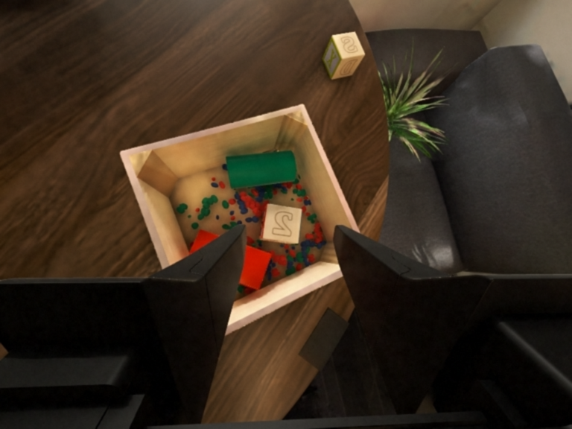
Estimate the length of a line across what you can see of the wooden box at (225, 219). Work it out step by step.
Actual size ≈ 13.2 cm
Opposite edges: (155, 250), (334, 172)
Size in the image = √((334 − 155)² + (250 − 172)²) = 195 px
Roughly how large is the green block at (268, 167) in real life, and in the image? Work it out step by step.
Actual size ≈ 5.8 cm
Opposite edges: (228, 172), (295, 164)
Size in the image = √((295 − 228)² + (172 − 164)²) = 67 px
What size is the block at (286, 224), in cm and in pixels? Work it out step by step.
Actual size ≈ 3.5 cm
Opposite edges: (261, 221), (300, 226)
Size in the image = √((300 − 261)² + (226 − 221)²) = 39 px
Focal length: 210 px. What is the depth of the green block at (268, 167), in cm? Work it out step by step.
Depth = focal length × actual size / size in the image = 210 × 5.8 / 67 = 18.2 cm
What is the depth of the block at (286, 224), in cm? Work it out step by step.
Depth = focal length × actual size / size in the image = 210 × 3.5 / 39 = 18.8 cm
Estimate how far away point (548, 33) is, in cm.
87.1
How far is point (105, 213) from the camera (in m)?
0.180
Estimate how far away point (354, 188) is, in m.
0.230
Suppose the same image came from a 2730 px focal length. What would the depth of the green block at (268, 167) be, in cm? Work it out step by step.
Depth = focal length × actual size / size in the image = 2730 × 5.8 / 67 = 236.3 cm
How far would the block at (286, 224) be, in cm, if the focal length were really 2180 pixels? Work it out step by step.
Depth = focal length × actual size / size in the image = 2180 × 3.5 / 39 = 195.6 cm
